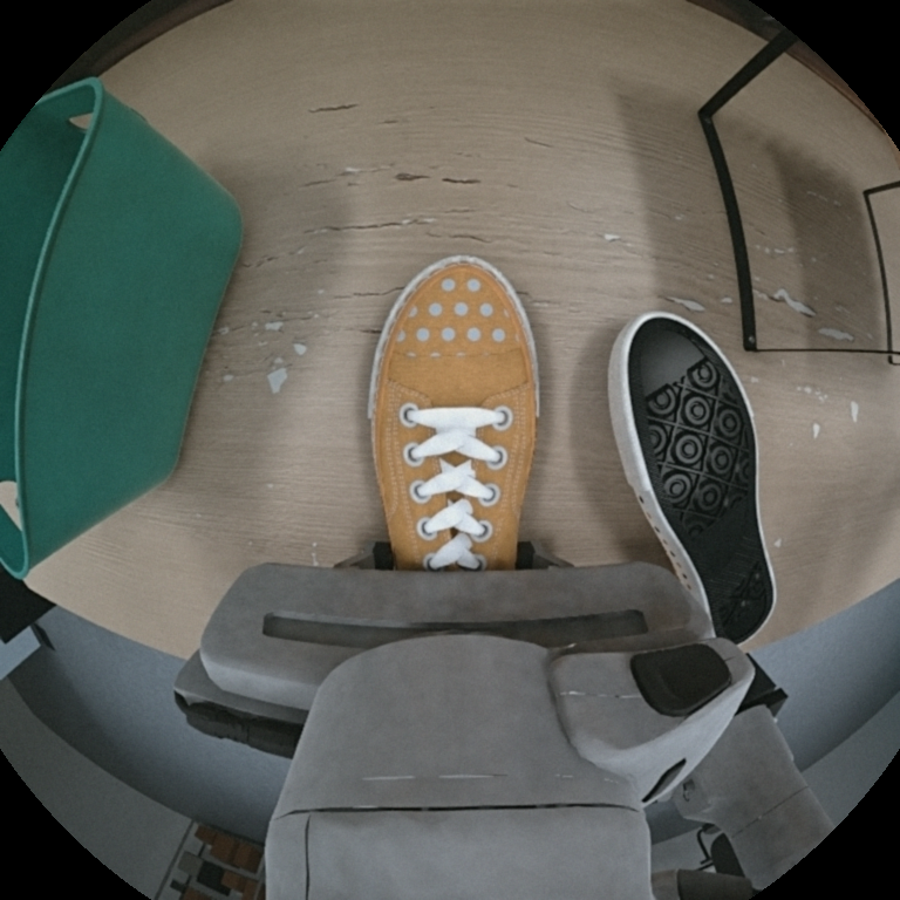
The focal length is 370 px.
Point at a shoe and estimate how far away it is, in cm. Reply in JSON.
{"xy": [451, 372], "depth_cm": 16.0}
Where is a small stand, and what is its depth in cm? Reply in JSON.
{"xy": [729, 198], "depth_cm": 17.3}
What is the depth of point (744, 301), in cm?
19.1
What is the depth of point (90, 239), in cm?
7.7
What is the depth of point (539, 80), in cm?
16.2
